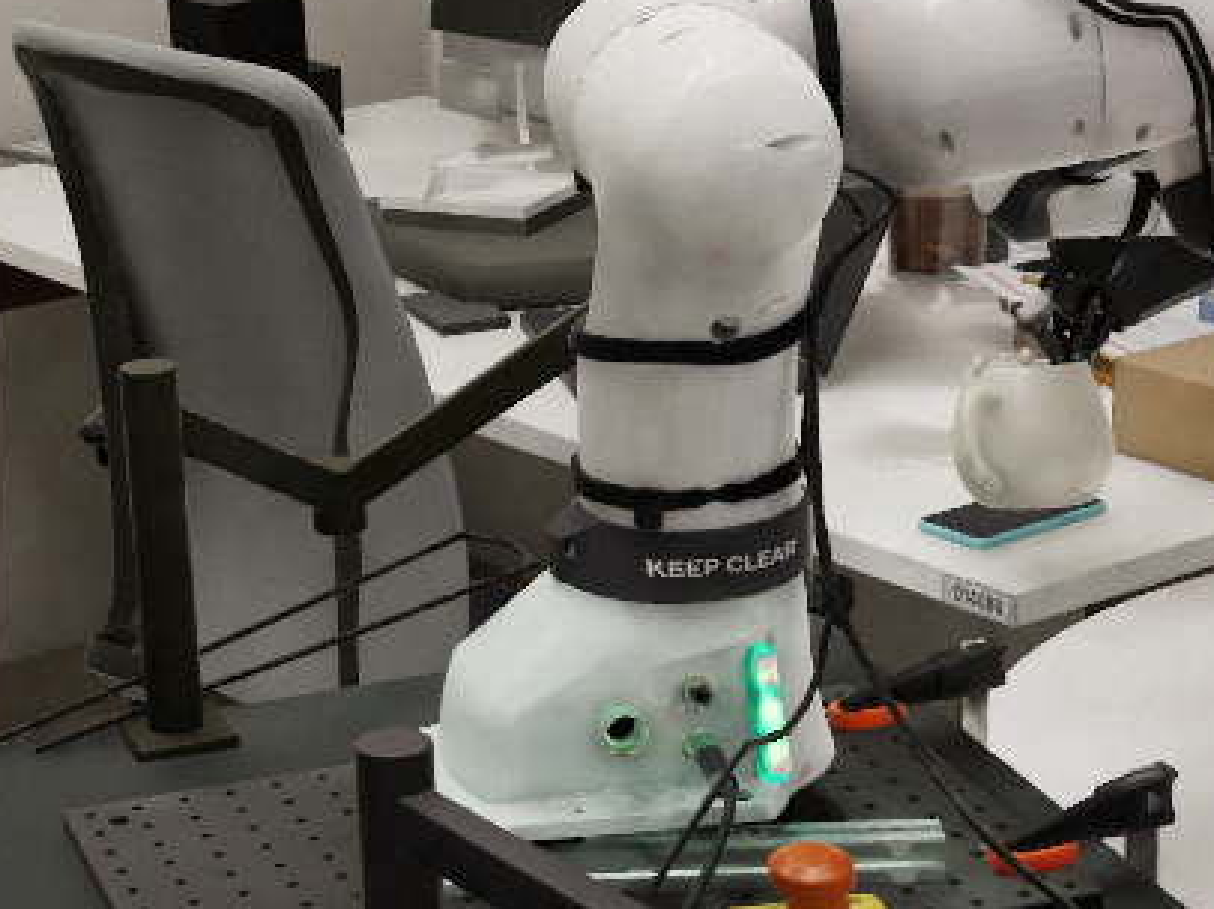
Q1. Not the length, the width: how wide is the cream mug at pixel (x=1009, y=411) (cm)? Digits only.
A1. 11

